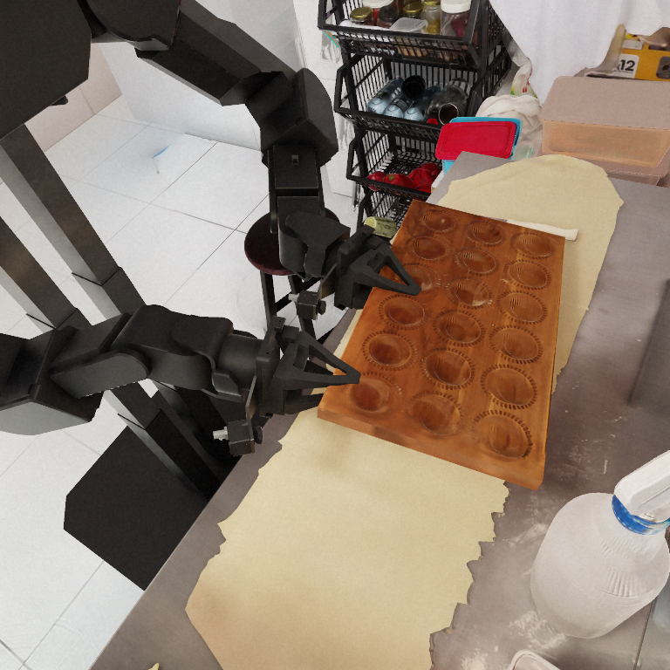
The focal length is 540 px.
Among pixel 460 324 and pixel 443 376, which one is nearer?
pixel 443 376

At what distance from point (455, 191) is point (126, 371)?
2.030 ft

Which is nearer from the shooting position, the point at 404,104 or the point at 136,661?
the point at 136,661

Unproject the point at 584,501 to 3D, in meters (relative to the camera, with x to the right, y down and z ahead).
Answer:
(0.193, 0.128, 0.419)

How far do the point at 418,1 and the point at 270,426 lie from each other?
1300 millimetres

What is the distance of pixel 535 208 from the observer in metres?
0.87

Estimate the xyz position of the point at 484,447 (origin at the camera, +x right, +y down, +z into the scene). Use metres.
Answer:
(0.143, 0.108, 0.521)

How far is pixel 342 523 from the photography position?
1.987ft

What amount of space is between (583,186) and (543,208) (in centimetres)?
8.3

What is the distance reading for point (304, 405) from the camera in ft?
1.89

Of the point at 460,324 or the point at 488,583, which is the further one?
the point at 460,324

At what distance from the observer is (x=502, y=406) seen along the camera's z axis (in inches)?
21.89

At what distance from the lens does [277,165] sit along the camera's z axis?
31.23 inches

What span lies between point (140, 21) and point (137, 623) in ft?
2.15

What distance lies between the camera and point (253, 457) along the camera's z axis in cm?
67.6

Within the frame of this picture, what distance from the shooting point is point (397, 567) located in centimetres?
56.8

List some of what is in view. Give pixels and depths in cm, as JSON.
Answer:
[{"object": "lidded box", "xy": [608, 149], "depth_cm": 100.5}, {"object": "wooden mould board", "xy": [487, 332], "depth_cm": 62.5}, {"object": "white spray bottle", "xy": [590, 576], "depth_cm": 38.9}]

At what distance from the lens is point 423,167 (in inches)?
70.35
